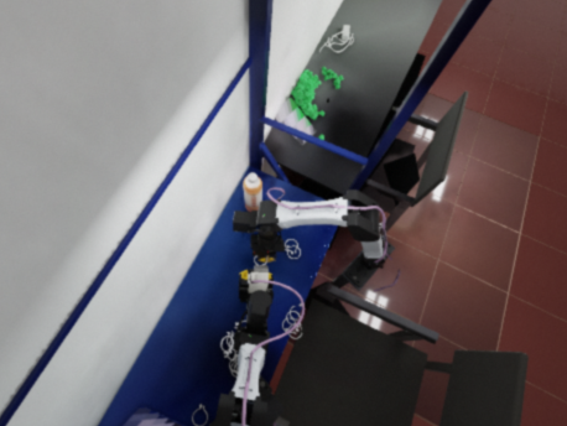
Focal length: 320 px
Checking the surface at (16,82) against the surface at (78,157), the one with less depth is the surface at (16,82).
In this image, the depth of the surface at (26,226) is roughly 36.6 cm.
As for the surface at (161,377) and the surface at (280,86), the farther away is the surface at (280,86).
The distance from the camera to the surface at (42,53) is 29.3 cm.
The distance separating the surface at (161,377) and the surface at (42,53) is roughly 94.7 cm.
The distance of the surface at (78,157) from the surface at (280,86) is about 94.7 cm.
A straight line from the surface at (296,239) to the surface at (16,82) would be 96.3 cm long.
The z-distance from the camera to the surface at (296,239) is 117.4 cm.
